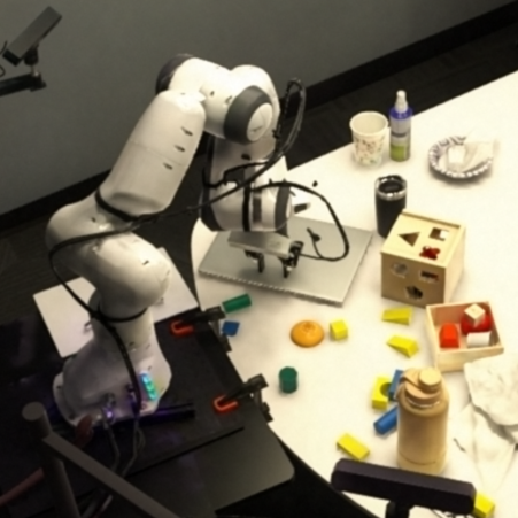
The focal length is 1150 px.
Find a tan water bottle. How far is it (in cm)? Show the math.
Location: (428, 451)
Endpoints: (397, 428), (447, 431)
Apparent size = sqrt((447 - 397)^2 + (431 - 428)^2) = 50 px
Physical size ≈ 9.0 cm
Distance = focal length * physical size / apparent size = 1150 * 9.0 / 50 = 207.0 cm
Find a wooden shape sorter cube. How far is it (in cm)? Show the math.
Location: (416, 231)
Endpoints: (411, 305), (432, 216)
Apparent size = sqrt((432 - 411)^2 + (305 - 216)^2) = 91 px
Physical size ≈ 19.5 cm
Distance = focal length * physical size / apparent size = 1150 * 19.5 / 91 = 246.4 cm
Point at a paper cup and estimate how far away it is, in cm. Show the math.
Location: (365, 136)
Endpoints: (369, 112), (369, 167)
Apparent size = 167 - 112 = 55 px
Physical size ≈ 13.2 cm
Distance = focal length * physical size / apparent size = 1150 * 13.2 / 55 = 276.0 cm
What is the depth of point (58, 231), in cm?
194.7
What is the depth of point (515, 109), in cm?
288.1
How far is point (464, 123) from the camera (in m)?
2.87
